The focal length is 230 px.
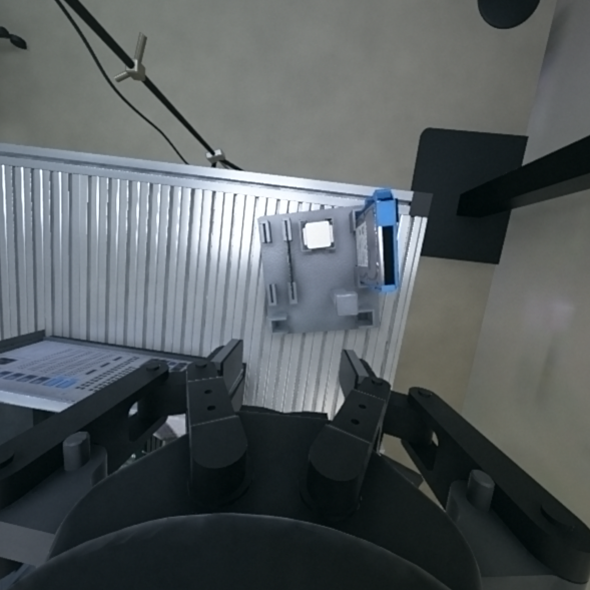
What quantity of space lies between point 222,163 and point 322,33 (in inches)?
34.09

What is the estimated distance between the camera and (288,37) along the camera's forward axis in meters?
1.099

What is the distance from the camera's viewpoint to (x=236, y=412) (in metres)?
0.079

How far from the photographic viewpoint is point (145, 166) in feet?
1.412

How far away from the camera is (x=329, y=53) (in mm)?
1094

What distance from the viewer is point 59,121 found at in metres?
1.245

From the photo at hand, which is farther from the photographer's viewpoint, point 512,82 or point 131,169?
point 512,82

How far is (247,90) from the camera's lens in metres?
1.147

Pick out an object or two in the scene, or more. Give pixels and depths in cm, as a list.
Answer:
- blue drive caddy [371, 228]: 28.8 cm
- processor chip [314, 235]: 40.0 cm
- grey parts holder [314, 302]: 43.5 cm

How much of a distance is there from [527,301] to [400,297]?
967mm

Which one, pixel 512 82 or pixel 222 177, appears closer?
pixel 222 177

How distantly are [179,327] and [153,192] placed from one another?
25.8 centimetres

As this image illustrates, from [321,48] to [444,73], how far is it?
0.591 meters

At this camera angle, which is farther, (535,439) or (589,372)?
(535,439)

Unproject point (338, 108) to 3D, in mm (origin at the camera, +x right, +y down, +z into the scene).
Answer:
(215, -910, 1124)

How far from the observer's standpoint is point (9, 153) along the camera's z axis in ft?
1.504

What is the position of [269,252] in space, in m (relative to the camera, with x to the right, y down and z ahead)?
(-0.044, -0.077, 0.428)

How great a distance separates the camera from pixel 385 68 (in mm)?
1083
